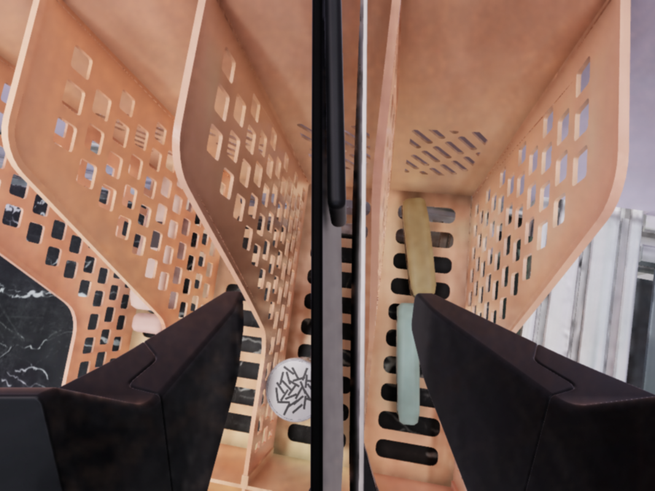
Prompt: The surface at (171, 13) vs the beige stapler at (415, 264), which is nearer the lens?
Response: surface at (171, 13)

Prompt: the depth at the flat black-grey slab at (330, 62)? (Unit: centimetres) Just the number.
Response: 12.5

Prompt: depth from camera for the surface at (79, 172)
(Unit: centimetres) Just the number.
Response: 34.3

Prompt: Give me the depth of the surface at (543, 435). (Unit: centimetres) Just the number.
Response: 6.3

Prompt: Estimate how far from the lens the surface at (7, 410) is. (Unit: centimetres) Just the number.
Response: 3.4

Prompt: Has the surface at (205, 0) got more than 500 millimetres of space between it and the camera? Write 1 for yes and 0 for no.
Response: 0

